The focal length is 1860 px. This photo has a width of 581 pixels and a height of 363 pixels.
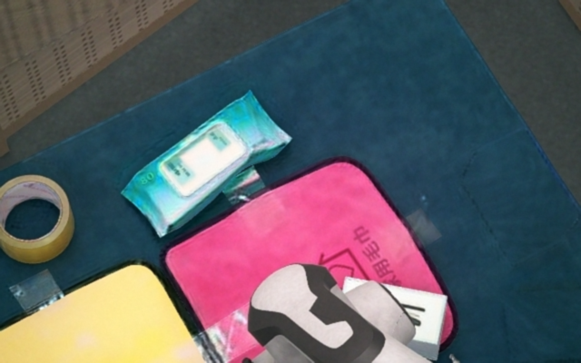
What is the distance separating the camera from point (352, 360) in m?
1.669

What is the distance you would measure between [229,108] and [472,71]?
1.078 ft

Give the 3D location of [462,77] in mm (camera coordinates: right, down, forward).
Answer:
(226, -137, 2448)

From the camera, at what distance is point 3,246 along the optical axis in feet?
7.639

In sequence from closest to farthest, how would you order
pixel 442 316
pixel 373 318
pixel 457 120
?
pixel 373 318
pixel 442 316
pixel 457 120

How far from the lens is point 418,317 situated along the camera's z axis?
2267mm

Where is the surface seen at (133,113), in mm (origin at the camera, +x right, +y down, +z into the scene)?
(-204, -88, 2428)

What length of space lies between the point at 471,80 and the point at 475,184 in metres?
0.149

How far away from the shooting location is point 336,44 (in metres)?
2.467

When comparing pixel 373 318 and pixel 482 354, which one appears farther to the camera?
pixel 482 354

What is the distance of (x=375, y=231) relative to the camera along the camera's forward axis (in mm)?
2360

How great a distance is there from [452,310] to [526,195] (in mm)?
186

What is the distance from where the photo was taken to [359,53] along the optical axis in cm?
246.2

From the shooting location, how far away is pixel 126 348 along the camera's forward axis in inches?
90.55

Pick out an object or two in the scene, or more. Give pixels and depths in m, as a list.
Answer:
- yellow tape roll (34, 182): 2.335 m
- teal wet wipes pack (192, 178): 2.345 m

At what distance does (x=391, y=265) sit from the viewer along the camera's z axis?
234.2cm

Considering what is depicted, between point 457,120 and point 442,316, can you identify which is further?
point 457,120

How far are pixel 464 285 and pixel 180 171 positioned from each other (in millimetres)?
384
